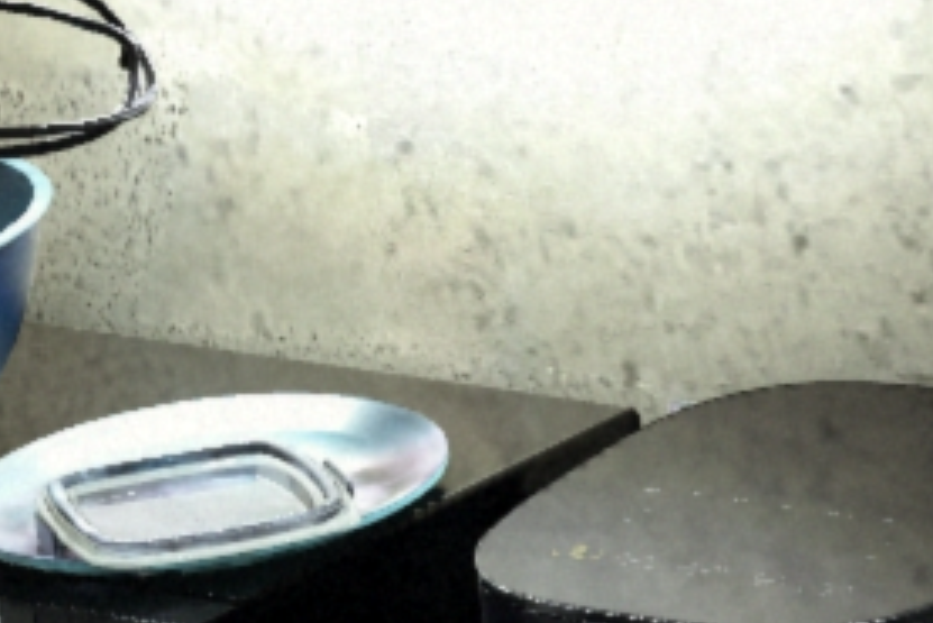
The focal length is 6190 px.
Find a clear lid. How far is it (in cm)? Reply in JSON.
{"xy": [274, 500], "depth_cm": 275.1}
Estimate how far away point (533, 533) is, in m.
2.668
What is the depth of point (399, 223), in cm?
298.3
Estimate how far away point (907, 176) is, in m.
2.783
